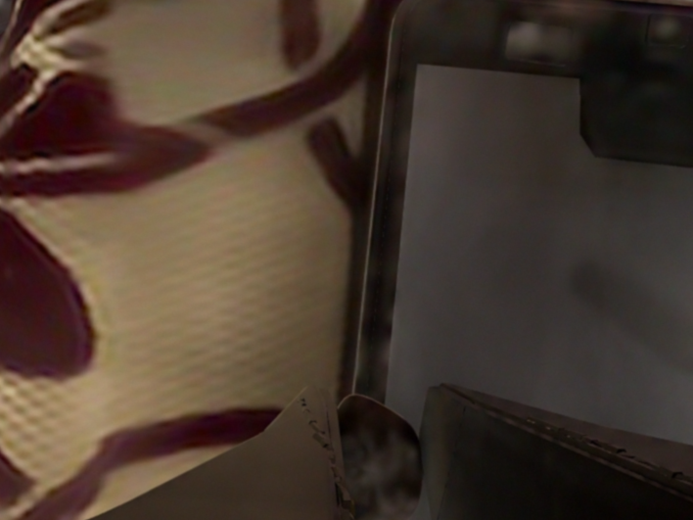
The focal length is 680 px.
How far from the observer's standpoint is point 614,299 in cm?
13.9

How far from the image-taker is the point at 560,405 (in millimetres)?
139

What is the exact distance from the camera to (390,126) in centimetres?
13.5

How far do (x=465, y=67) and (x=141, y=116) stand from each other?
0.065m

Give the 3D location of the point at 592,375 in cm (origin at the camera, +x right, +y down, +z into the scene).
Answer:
(4.9, 2.3, 13.9)

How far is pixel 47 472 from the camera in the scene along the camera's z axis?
0.409 ft

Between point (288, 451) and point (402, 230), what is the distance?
0.306ft

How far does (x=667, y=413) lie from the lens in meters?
0.140

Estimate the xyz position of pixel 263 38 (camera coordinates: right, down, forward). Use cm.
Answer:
(-1.7, -4.5, 13.5)

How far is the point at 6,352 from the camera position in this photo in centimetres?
12.4

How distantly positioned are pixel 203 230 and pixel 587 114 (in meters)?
0.080

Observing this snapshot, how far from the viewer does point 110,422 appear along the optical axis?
128 mm

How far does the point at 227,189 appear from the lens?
13.4 cm

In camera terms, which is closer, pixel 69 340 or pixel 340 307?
pixel 69 340

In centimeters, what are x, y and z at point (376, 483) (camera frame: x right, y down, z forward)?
(0.4, 3.1, 9.5)

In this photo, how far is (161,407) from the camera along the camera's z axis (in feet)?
0.432

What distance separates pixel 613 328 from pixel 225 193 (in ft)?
0.269

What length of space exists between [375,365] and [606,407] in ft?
0.153

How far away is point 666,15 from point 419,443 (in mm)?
99

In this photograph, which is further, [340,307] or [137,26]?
[340,307]
